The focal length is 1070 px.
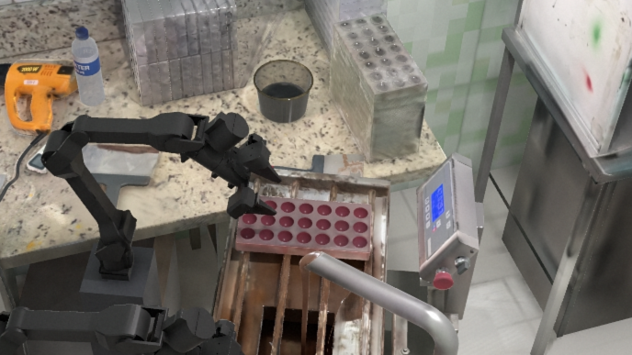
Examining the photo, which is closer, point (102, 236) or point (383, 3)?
point (102, 236)

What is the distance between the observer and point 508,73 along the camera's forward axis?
3153mm

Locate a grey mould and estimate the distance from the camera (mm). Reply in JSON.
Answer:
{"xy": [179, 11], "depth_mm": 2593}

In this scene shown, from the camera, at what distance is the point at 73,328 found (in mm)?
1738

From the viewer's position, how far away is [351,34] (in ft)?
8.60

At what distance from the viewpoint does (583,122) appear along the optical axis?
9.114 feet

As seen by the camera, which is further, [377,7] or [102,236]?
[377,7]

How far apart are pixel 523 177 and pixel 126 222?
1.59 meters

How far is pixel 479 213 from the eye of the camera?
6.615 ft

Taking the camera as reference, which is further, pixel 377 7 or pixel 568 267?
pixel 568 267

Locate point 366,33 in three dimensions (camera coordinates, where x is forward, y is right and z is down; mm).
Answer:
(2627, 125, -354)

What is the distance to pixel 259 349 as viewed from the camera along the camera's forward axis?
2.20 m

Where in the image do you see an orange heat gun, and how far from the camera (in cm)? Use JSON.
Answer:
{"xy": [49, 82], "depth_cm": 273.4}

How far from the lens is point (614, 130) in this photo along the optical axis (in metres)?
2.67

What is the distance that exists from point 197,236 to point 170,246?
0.41m

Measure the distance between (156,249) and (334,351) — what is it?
1200 mm

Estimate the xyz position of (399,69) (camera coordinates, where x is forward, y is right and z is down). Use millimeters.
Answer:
(2531, 197, -257)

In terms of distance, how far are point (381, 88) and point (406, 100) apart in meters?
0.07

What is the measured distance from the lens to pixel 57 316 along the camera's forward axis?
175.7 cm
